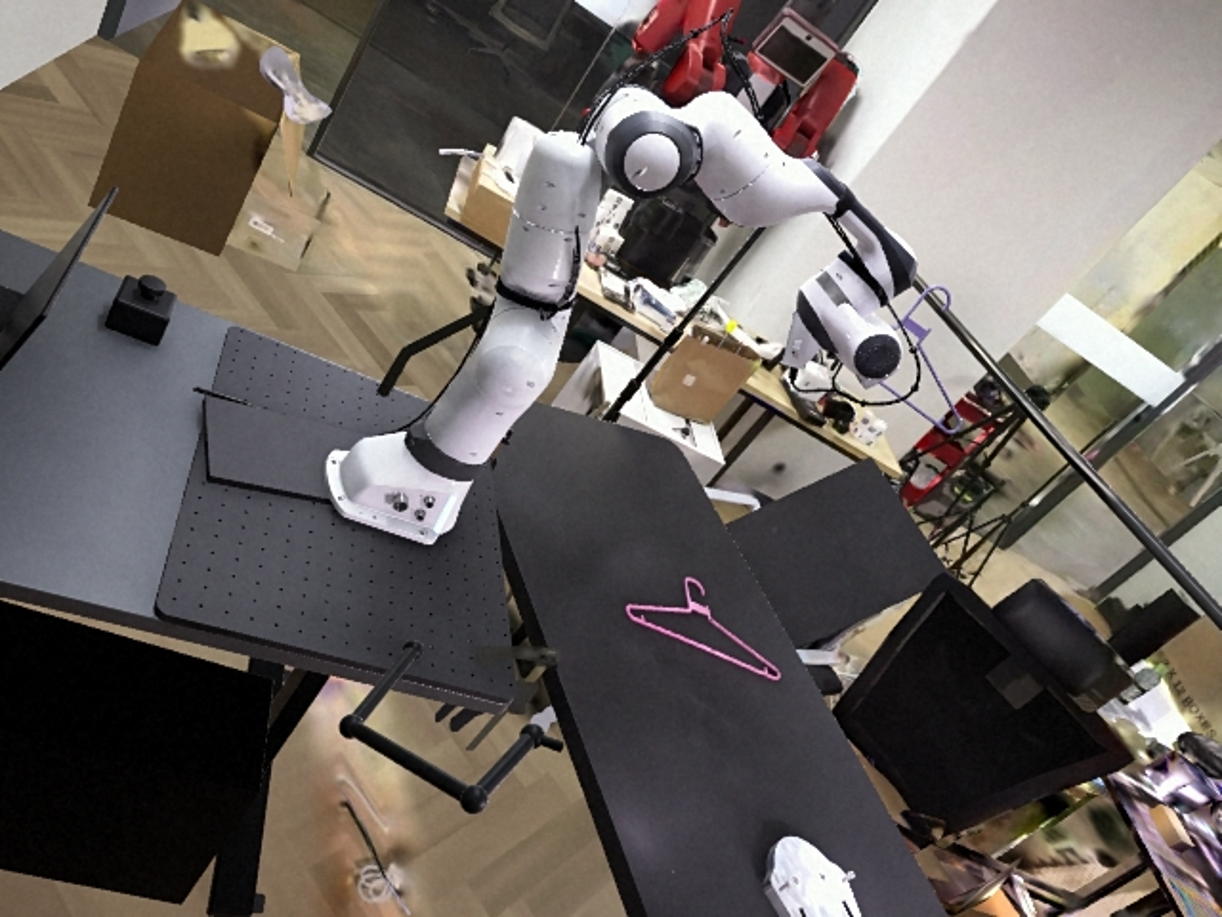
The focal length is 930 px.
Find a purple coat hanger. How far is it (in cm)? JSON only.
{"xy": [923, 331], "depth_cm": 167.3}
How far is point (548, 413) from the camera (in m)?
2.179
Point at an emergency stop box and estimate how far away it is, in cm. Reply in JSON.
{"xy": [136, 312], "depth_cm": 140.2}
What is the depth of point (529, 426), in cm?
208.3
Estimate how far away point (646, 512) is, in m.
2.107
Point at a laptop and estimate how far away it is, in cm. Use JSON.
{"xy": [14, 312], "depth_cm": 129.4}
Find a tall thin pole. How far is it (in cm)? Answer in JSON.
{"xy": [1108, 493], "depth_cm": 141.7}
